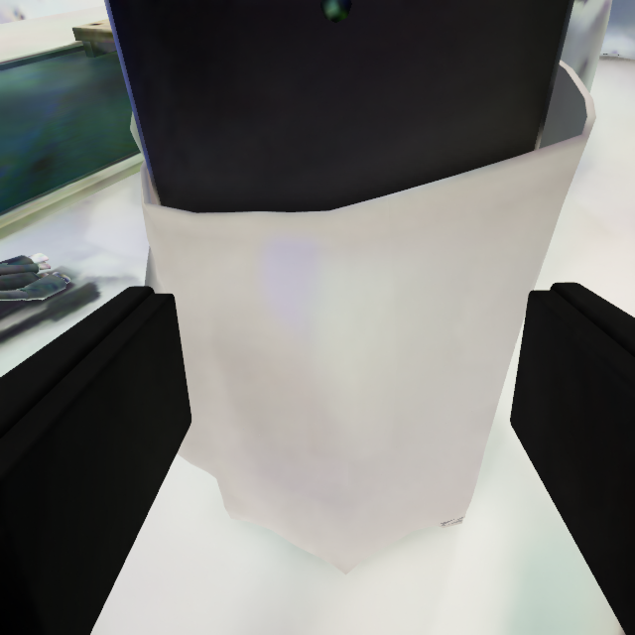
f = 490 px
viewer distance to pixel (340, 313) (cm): 8
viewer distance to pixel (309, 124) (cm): 8
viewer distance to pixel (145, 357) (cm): 6
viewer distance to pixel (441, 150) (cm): 8
